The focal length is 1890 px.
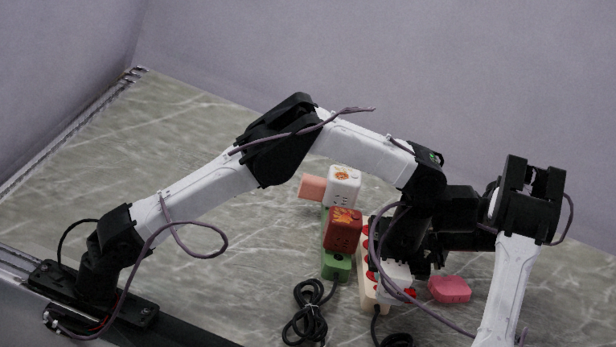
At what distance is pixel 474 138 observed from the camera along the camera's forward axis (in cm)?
347.6

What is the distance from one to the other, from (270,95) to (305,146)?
812mm

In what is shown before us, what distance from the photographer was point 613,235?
3459mm

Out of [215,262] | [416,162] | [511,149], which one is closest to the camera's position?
[416,162]

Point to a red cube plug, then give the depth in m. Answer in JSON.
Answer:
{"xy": [347, 225], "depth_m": 3.123}

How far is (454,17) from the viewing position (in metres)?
3.384

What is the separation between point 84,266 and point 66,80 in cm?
58.0

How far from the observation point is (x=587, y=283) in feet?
10.914

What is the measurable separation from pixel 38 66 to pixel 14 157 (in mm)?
189

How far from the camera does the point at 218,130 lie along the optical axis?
136.41 inches

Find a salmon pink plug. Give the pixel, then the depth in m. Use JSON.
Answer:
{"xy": [312, 184], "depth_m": 3.250}

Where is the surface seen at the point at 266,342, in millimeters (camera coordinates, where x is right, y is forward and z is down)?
(-64, 2944, 263)

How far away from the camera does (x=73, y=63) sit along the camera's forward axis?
131.57 inches

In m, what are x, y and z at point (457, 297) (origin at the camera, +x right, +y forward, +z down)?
(0.250, 3.164, 0.207)

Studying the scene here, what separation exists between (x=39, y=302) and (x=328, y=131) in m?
0.515

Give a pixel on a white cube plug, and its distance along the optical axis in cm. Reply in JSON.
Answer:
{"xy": [339, 183], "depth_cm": 323.8}

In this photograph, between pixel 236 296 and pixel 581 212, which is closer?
pixel 236 296

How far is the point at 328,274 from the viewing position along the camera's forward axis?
10.255 ft

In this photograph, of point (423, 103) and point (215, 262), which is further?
point (423, 103)

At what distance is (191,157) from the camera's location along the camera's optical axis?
11.030 feet
